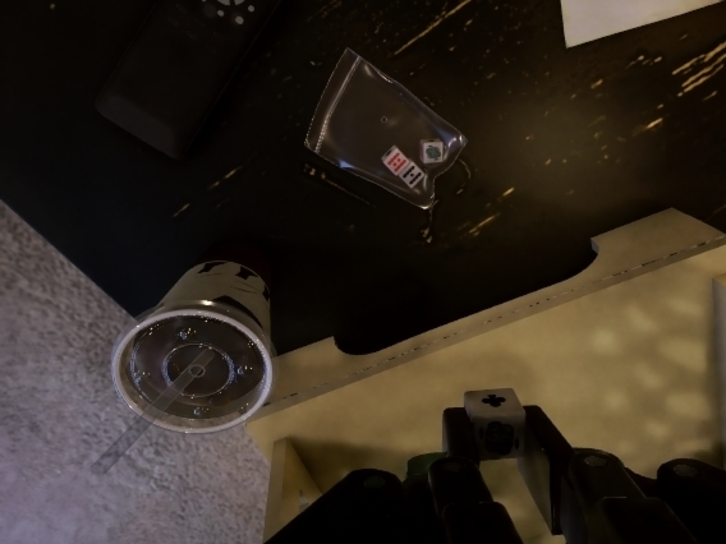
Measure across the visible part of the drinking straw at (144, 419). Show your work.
True size ≈ 8.2 cm
Endpoints: (95, 473), (197, 363)
Apparent size = √((197 - 95)² + (473 - 363)²) = 150 px
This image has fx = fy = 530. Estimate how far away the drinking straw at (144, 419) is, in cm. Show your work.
Depth = focal length · true size / apparent size = 530 · 8.2 / 150 = 29.0 cm
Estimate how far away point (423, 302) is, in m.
0.495
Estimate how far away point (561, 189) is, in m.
0.465
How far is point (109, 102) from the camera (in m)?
0.361
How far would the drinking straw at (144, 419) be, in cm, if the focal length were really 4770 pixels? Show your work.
Depth = focal length · true size / apparent size = 4770 · 8.2 / 150 = 260.8 cm
